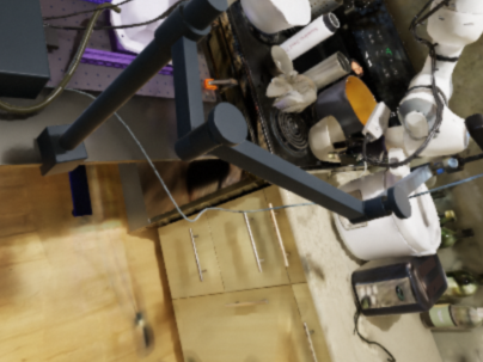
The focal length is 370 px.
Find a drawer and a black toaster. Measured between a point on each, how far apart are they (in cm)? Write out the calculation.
Drawer: pixel (183, 247), depth ≈ 152.2 cm
Black toaster: pixel (422, 290), depth ≈ 101.9 cm
Gap across the image ≈ 71.0 cm
Depth gap = 152.2 - 101.9 = 50.3 cm
Total distance = √(gap across the image² + depth gap²) = √(71.0² + 50.3²) = 87.0 cm
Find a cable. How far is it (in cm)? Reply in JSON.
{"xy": [47, 102], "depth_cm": 67.3}
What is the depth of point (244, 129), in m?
0.329
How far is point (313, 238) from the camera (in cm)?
111.0
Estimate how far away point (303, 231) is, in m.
1.089
